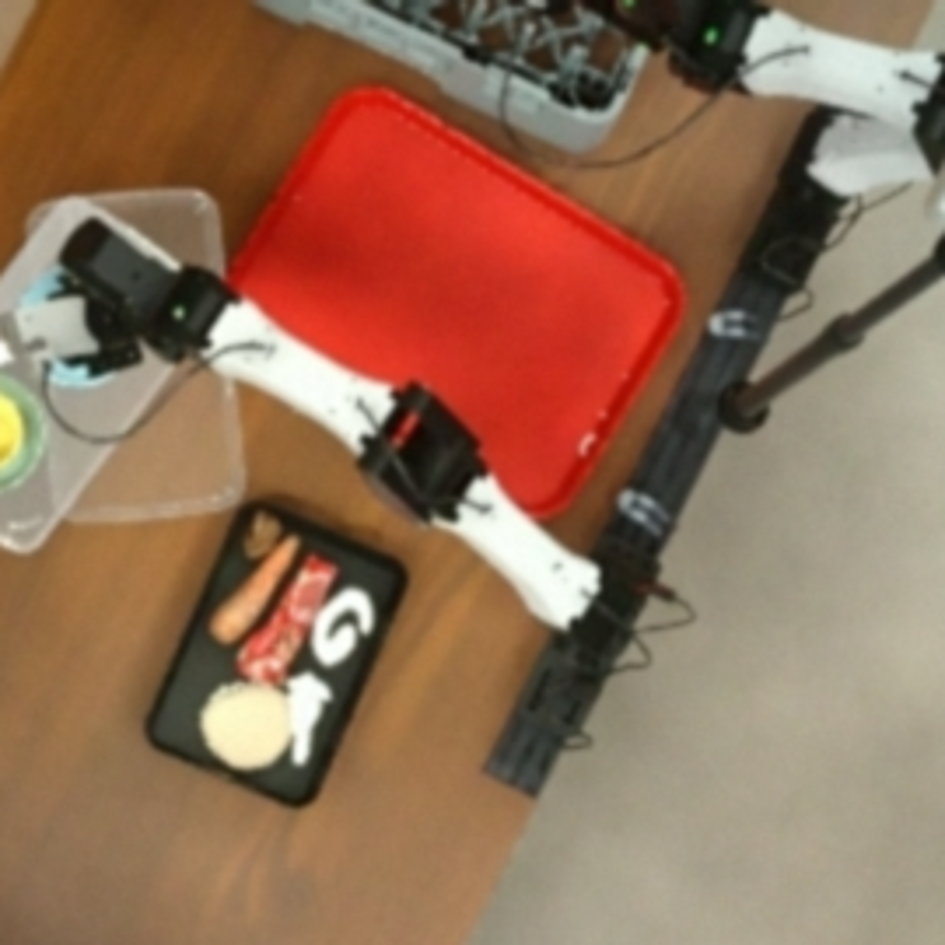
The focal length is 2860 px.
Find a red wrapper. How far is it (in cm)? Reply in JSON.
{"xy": [309, 596], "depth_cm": 281.9}
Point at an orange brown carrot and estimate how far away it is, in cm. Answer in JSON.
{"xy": [232, 610], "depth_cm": 280.1}
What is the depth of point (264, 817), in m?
2.826
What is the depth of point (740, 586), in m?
3.651
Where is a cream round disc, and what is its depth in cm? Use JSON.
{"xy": [257, 729], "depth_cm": 282.6}
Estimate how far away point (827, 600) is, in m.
3.657
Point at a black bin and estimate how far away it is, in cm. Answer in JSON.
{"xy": [197, 656], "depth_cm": 283.0}
